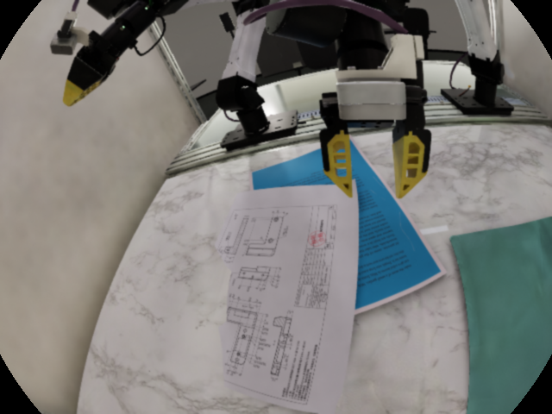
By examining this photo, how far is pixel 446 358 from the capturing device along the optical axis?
0.122m

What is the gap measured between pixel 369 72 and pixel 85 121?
1.866 feet

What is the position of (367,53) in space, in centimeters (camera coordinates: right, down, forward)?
(8.4, -14.0, 15.0)

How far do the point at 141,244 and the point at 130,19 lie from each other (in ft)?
1.388

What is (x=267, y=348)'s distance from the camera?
7.60 inches

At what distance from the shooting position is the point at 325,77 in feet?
2.403

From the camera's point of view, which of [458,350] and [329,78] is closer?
[458,350]

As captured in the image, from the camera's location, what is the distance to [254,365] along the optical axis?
0.183 metres

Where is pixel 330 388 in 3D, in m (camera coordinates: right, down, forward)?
(0.051, 0.170, 0.147)

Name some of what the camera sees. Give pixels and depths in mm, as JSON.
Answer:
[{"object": "blue paper sheet", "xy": [397, 235], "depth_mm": 231}, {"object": "white printed paper", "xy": [270, 322], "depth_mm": 213}]

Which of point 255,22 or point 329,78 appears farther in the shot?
point 329,78

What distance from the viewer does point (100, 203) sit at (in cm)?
38.4

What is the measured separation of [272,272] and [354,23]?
293 millimetres

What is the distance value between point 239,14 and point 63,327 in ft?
2.616

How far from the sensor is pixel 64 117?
0.280 meters

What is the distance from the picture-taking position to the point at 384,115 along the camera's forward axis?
0.346 ft

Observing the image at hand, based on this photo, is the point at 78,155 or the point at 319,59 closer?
the point at 78,155

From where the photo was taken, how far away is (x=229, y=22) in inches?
38.46
